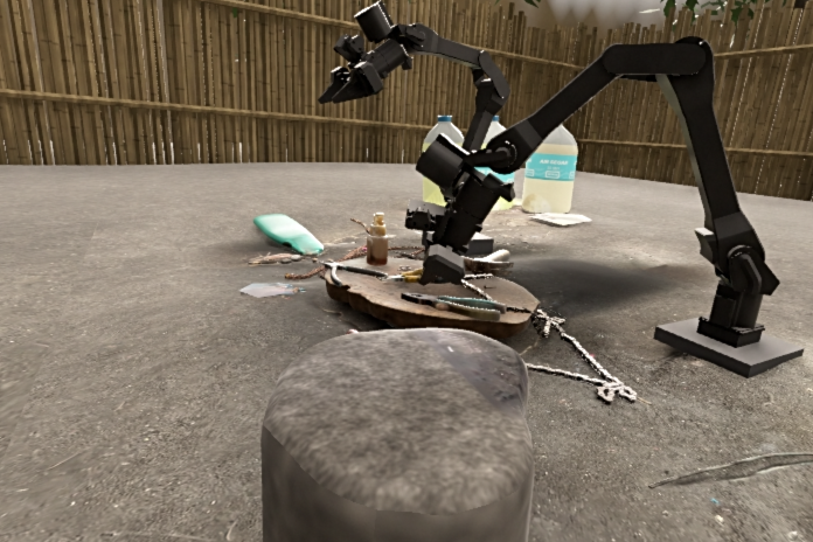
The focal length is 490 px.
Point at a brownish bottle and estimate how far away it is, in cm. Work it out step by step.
Location: (373, 243)
Edge pixels: (377, 216), (377, 266)
Span in the image = 266 - 216 = 50 px
Real span ~ 9.5 cm
Depth = focal length * real span / span in the image = 490 * 9.5 / 50 = 93.1 cm
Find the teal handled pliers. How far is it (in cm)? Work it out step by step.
Location: (476, 312)
Edge pixels: (400, 298), (504, 313)
Span in the image = sqrt((504 - 400)**2 + (313 - 298)**2) = 105 px
Real span ~ 16.1 cm
Depth = focal length * real span / span in the image = 490 * 16.1 / 105 = 75.1 cm
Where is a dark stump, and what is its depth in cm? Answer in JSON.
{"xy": [366, 530], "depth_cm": 24.1}
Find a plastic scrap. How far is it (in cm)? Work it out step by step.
Location: (278, 290)
Edge pixels: (240, 291), (304, 288)
Span in the image = sqrt((304 - 240)**2 + (291 - 288)**2) = 64 px
Real span ~ 11.2 cm
Depth = focal length * real span / span in the image = 490 * 11.2 / 64 = 85.8 cm
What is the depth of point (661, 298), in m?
0.954
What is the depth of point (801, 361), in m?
0.674
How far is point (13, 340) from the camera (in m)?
0.720
